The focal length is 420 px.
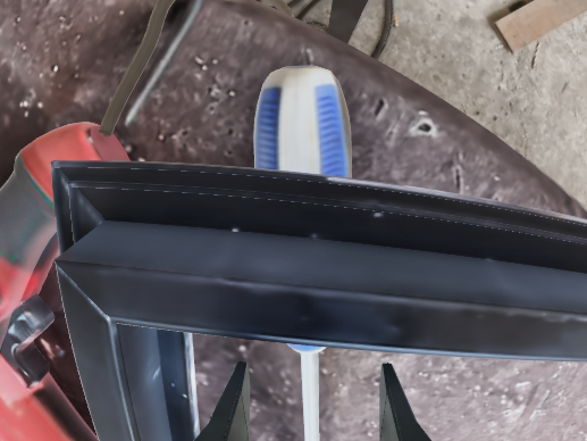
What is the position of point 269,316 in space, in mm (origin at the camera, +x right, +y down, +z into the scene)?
(-6, 25, 106)

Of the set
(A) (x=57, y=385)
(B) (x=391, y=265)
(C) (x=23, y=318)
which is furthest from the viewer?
(A) (x=57, y=385)

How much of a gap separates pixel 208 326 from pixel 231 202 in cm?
4.2

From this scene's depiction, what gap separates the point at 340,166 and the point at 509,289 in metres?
0.067

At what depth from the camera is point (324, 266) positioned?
0.115m

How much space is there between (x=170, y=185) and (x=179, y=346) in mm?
60

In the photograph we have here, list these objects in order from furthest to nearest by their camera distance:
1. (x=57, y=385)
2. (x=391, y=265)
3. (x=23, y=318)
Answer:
(x=57, y=385) → (x=23, y=318) → (x=391, y=265)

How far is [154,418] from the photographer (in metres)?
0.143

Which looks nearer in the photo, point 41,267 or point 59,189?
point 59,189

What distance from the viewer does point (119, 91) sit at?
146 millimetres

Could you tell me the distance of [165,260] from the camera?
0.361 ft

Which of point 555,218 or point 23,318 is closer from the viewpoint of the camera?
point 555,218

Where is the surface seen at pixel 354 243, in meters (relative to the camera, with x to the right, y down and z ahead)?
(0.020, 0.007, 0.134)

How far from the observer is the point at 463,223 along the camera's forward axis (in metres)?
0.129

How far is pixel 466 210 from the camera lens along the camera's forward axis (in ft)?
0.425

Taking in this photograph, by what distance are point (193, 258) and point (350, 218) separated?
51mm

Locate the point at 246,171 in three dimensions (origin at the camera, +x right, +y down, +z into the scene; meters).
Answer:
(-0.014, -0.015, 0.128)

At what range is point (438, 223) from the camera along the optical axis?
0.132 m

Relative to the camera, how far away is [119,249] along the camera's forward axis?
115 mm

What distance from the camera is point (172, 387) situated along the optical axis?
0.155 m

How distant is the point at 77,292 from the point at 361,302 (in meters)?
0.079

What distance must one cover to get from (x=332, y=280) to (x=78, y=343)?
0.079m
